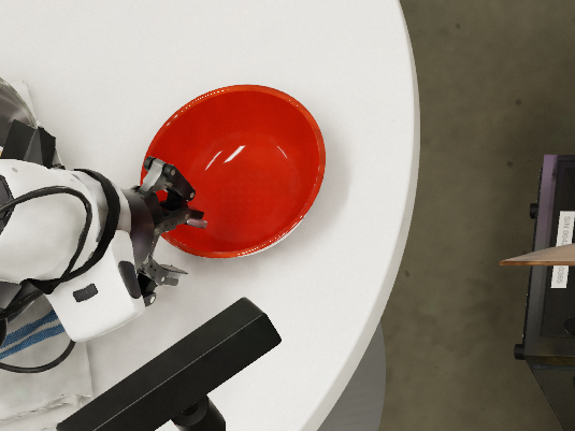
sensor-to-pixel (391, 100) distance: 275 cm
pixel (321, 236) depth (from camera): 271 cm
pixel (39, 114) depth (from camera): 284 cm
